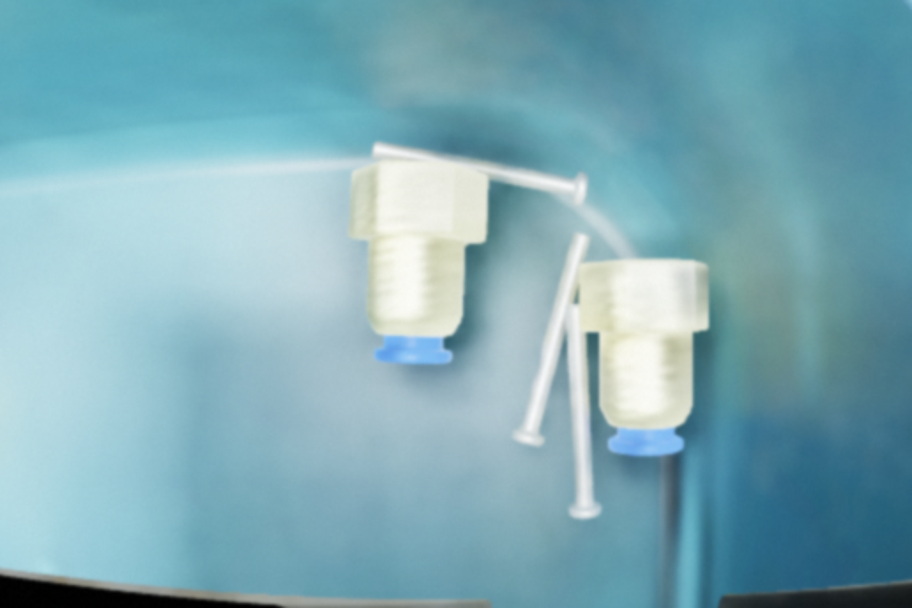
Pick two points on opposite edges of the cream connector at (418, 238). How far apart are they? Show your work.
Actual span ≈ 2.6 cm
Edges: (418, 160), (418, 364)
Span in the image = 364 − 160 = 204 px
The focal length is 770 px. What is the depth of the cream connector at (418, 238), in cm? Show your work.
Depth = focal length × actual span / span in the image = 770 × 2.6 / 204 = 9.8 cm
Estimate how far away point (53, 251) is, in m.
0.11
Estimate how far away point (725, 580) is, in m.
0.11
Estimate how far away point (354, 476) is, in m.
0.11
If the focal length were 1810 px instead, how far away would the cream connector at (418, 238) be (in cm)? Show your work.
Depth = focal length × actual span / span in the image = 1810 × 2.6 / 204 = 23.1 cm
